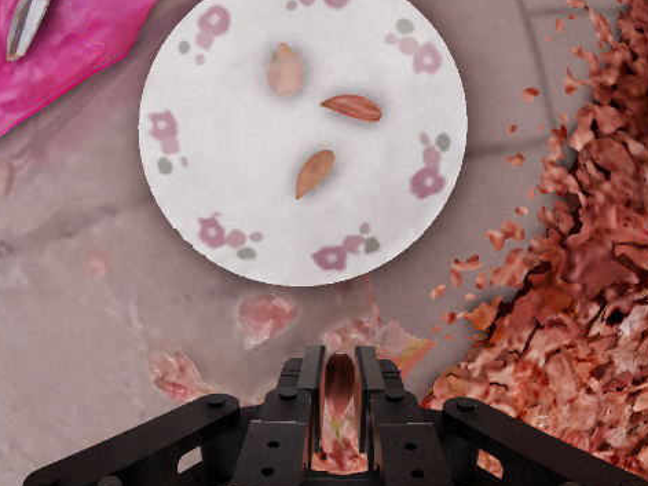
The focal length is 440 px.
deeper of the point at x=575, y=304 and the reddish garlic clove at x=339, y=376	the point at x=575, y=304
the reddish garlic clove at x=339, y=376 distance from the garlic husk at x=180, y=380	13 cm
3D distance between the point at x=549, y=455 and the point at x=130, y=79	25 cm
3D dist the point at x=584, y=6 to the point at x=19, y=321	40 cm
front-most of the point at x=161, y=404, the point at x=549, y=455	the point at x=549, y=455
farther of the point at x=19, y=321 and the point at x=584, y=6	the point at x=19, y=321
the garlic husk at x=180, y=380 depth	24 cm
the point at x=130, y=79 distance to camera	22 cm
